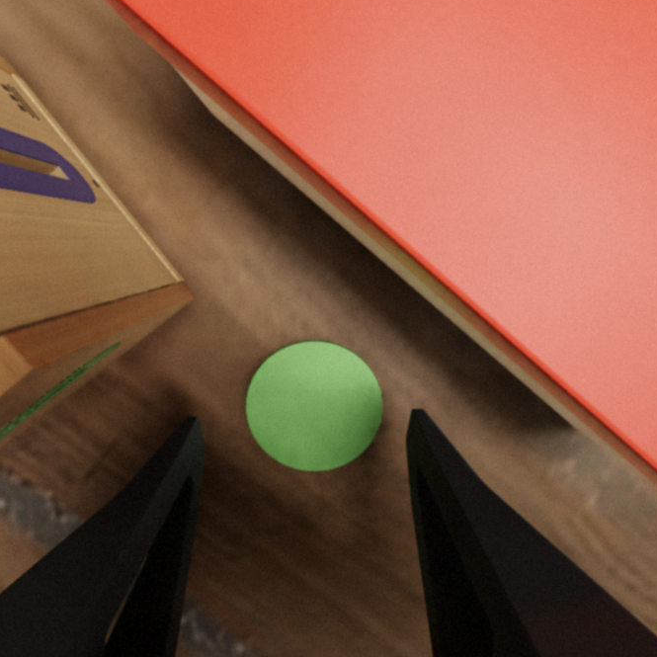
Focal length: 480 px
What depth does the camera see the green disc at (306, 417) at (cm)?
Roughly 15.0 cm
For this image, determine the depth of the surface at (41, 527). [cm]
Roughly 15.9 cm
What distance separates the surface at (363, 16) from the camera (cm)?
Roughly 6.0 cm
Guess how far the surface at (590, 316) is from the lens. [cm]
Roughly 6.7 cm
Does the surface at (246, 609) sit beyond the 40 cm mark from the camera? Reply YES or NO.
NO
